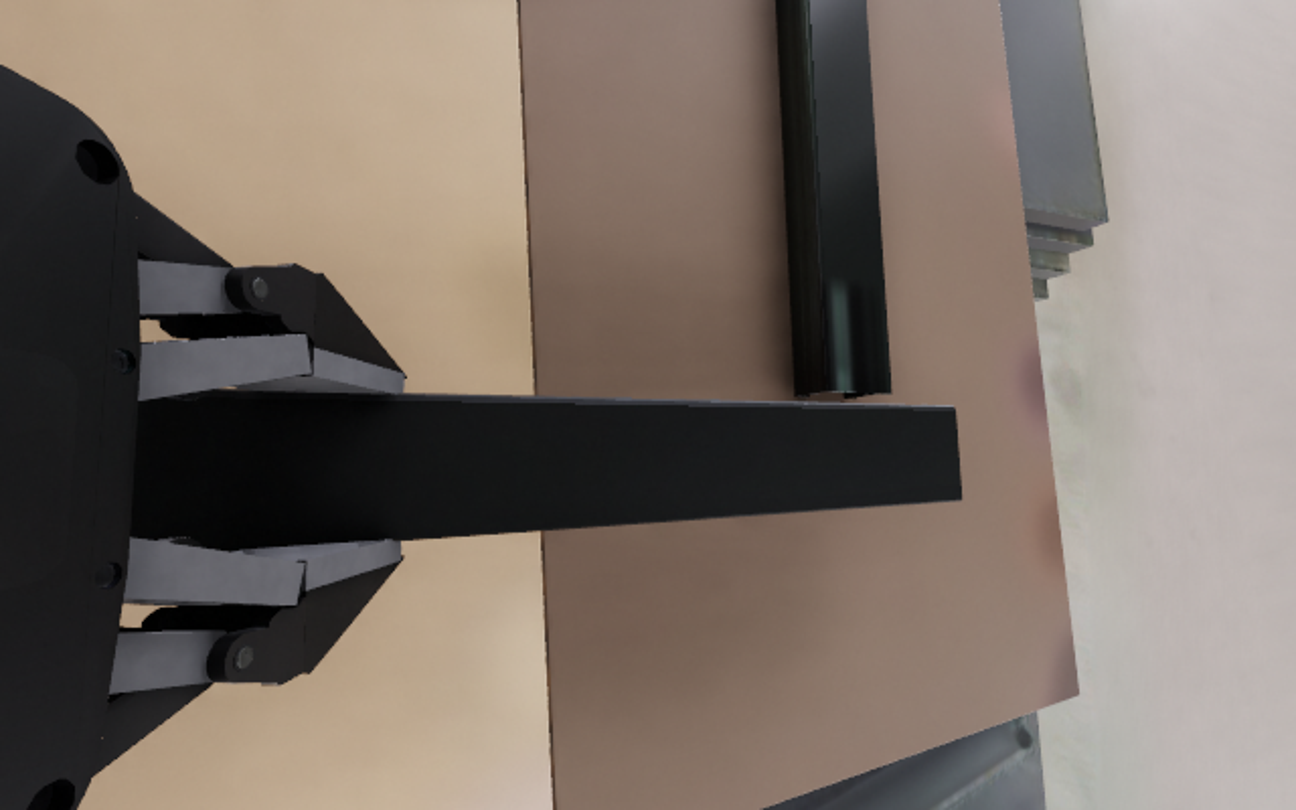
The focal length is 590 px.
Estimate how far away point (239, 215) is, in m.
0.191
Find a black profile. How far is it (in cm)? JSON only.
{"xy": [365, 452], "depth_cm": 14.8}
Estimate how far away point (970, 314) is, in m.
0.329
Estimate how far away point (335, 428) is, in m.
0.145
